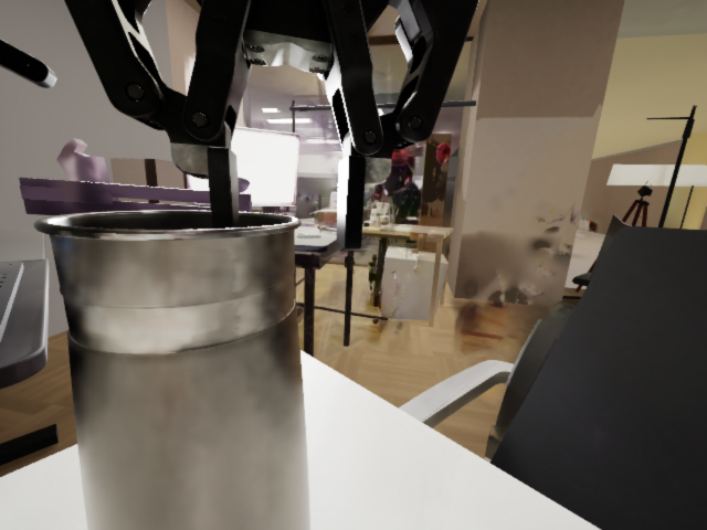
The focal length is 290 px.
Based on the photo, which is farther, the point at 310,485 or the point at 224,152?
the point at 310,485

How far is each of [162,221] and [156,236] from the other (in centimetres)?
7.8

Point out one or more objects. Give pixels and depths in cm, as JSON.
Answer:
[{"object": "silver metal jug", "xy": [192, 321], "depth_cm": 8.7}]

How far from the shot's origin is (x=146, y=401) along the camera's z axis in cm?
8.7

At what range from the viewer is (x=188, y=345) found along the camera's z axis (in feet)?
0.288

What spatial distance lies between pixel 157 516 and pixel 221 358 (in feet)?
0.180

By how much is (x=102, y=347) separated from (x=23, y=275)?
725 millimetres

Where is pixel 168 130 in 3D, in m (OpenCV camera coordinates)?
(-0.063, -0.046, 0.100)

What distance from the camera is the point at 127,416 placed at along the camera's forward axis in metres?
0.087

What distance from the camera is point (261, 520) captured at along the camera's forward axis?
4.37 inches

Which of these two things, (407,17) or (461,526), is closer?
(407,17)

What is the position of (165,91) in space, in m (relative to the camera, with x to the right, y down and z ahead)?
(-0.063, -0.058, 0.098)

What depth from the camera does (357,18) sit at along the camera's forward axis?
9.7 cm

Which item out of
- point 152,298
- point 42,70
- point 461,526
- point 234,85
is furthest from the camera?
point 42,70

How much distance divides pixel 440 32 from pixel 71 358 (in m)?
0.167

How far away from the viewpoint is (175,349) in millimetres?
87

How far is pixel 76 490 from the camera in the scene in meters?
0.239

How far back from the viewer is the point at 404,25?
0.395 ft
